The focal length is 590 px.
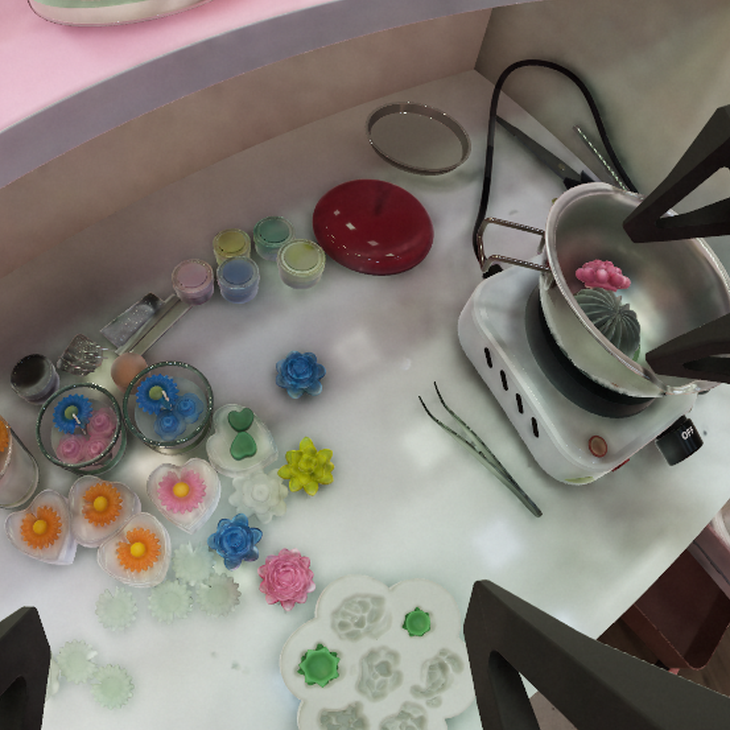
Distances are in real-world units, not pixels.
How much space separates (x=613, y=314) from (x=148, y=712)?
0.376 meters

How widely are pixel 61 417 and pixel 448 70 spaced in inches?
20.32

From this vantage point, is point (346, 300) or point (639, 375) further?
point (346, 300)

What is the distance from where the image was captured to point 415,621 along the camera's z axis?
0.325m

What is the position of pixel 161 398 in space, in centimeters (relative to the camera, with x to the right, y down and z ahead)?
(-12.5, 1.9, 34.8)

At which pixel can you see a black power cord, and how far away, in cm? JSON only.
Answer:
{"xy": [599, 123], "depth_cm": 50.5}

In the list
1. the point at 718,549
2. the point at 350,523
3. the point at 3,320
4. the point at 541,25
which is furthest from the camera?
the point at 718,549

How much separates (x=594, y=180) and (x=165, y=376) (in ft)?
1.494

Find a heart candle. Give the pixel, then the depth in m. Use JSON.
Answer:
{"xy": [147, 544], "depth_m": 0.318}

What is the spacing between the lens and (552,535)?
0.384 m

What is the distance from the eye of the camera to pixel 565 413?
0.368 meters

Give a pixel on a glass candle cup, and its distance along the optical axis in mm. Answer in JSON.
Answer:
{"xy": [176, 396], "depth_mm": 349}

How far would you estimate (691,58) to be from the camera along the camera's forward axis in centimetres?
39.8

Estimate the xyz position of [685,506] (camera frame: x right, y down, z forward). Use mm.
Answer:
(259, 97, 412)

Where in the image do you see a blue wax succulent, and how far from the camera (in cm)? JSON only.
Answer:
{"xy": [242, 541], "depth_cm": 33.7}

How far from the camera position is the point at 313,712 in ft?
0.949

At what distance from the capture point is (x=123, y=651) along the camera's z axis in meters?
0.306

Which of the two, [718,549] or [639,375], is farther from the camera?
[718,549]

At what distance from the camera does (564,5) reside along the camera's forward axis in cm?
46.7

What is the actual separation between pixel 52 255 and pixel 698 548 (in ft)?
2.930

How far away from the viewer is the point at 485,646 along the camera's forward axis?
0.335 ft
